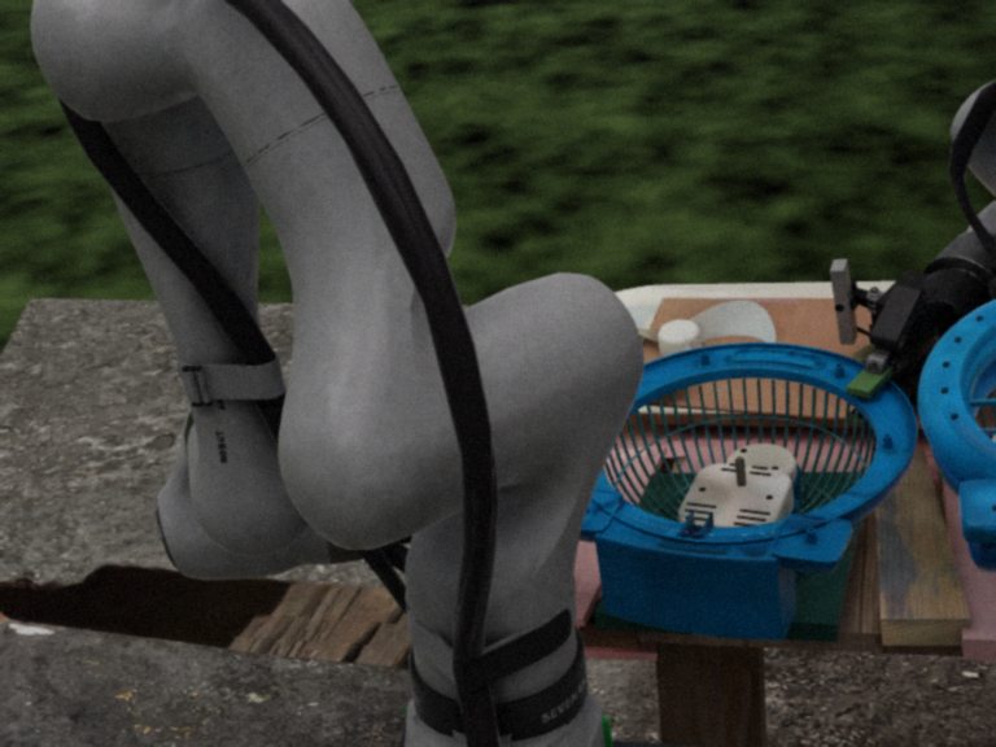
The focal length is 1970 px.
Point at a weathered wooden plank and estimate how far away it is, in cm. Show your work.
Location: (931, 592)
Edges: (878, 551), (950, 547)
Size in the image = √((950 − 878)² + (551 − 547)²) = 72 px
Actual size ≈ 6.0 cm
Distance = focal length × actual size ÷ size in the image = 1970 × 6.0 ÷ 72 = 164.2 cm
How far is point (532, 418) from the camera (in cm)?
119.8
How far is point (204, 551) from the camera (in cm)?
157.3
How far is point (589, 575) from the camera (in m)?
1.700
